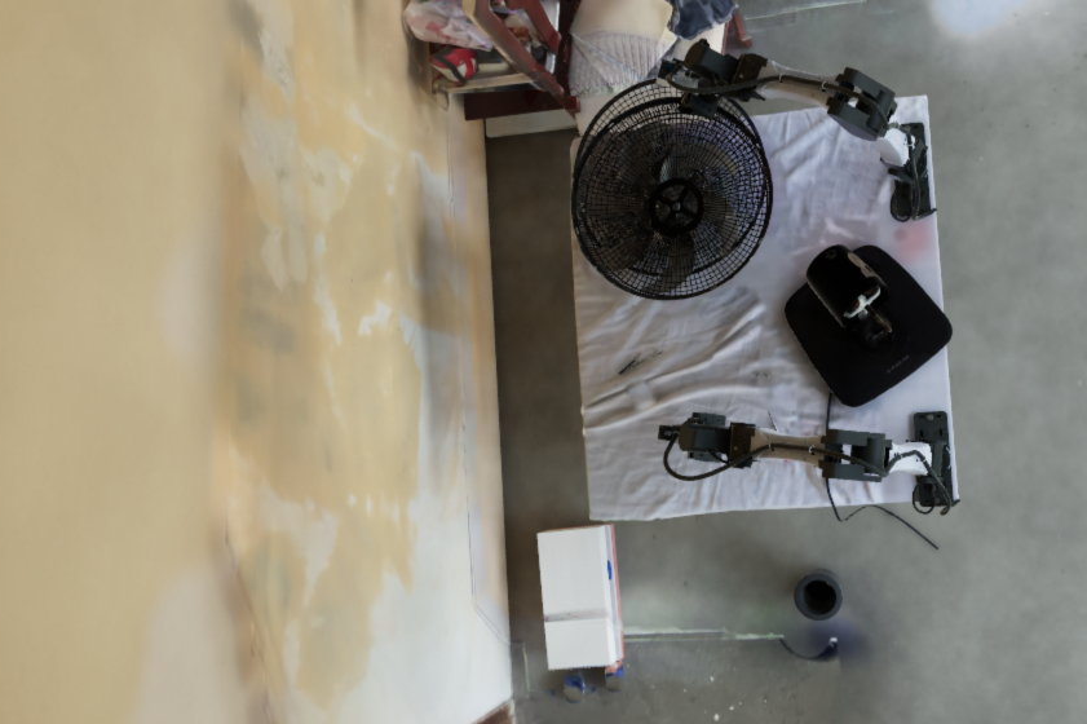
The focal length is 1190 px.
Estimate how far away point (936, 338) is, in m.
2.486
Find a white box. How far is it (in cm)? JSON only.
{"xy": [570, 590], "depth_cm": 330.5}
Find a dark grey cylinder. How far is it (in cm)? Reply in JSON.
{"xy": [818, 592], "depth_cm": 331.4}
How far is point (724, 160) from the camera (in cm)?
259.9
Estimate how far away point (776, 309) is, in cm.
260.2
